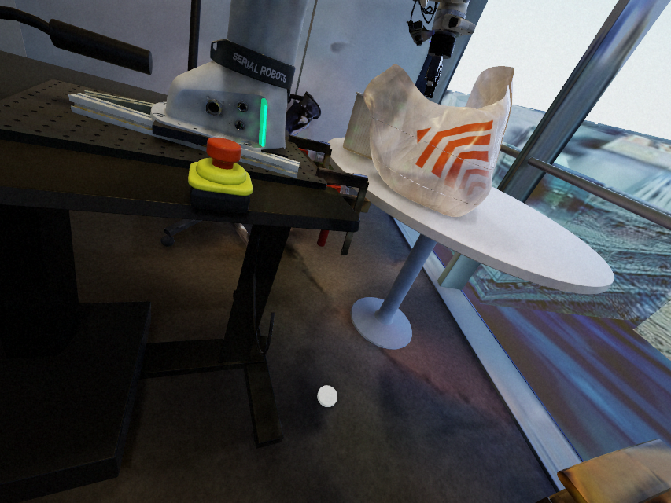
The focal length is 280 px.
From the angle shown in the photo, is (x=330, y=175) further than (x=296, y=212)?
Yes

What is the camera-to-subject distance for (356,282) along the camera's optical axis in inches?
63.38

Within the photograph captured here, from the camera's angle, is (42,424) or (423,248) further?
(423,248)

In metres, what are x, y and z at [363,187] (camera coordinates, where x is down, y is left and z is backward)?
(-0.136, -0.064, -0.588)

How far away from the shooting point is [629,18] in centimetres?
106.3

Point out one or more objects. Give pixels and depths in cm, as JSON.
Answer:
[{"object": "stop switch", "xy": [214, 192], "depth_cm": 34.1}, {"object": "plastic bag", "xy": [418, 145], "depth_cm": 63.5}]

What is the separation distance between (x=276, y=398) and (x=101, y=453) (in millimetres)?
462

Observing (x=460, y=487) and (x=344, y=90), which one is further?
(x=344, y=90)

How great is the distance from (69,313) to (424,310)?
4.810 feet

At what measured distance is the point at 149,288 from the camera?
115.5 centimetres

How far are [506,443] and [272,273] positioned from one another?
1.13 meters

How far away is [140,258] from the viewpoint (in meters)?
1.27

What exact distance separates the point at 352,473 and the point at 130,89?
1.19 m

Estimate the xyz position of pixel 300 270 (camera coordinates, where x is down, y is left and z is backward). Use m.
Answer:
(0.108, 0.181, -1.543)

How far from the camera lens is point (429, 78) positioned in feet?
2.71

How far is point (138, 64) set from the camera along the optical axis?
0.44 metres

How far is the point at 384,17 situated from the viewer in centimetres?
218.1

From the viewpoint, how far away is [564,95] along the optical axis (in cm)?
122.0
